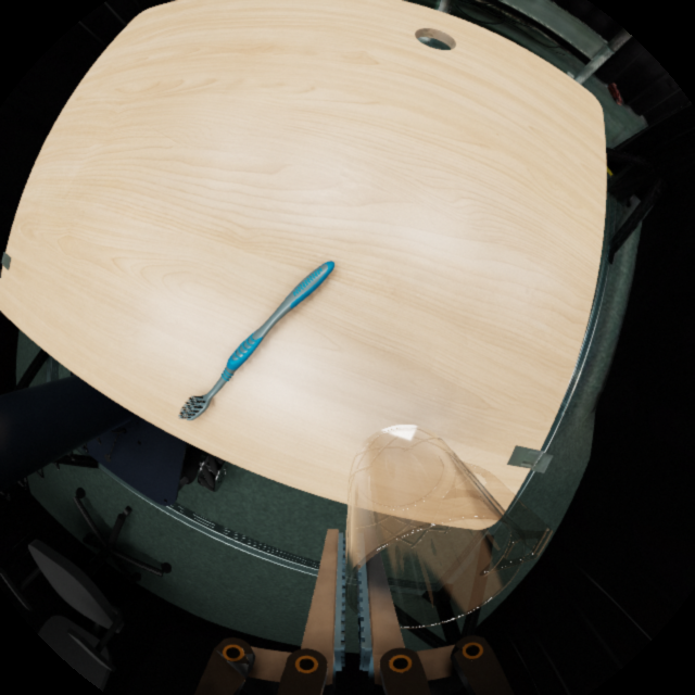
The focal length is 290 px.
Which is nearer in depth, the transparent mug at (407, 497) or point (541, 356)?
transparent mug at (407, 497)
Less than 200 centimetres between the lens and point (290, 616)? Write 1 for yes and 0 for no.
1
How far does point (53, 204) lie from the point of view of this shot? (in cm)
20.7
